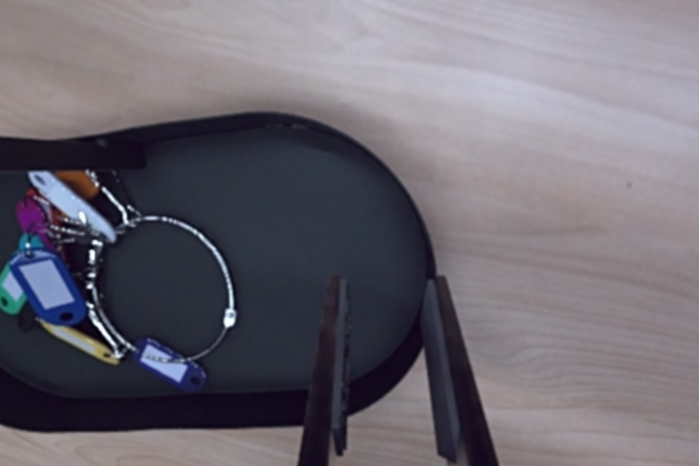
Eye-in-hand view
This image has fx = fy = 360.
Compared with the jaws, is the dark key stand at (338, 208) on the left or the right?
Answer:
Left, no doubt.
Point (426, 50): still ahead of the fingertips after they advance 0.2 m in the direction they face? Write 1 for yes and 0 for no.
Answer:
0
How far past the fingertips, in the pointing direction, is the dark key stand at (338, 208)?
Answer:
0.064 m along the approach axis.
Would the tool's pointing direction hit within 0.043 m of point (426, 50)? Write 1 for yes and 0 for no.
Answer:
0
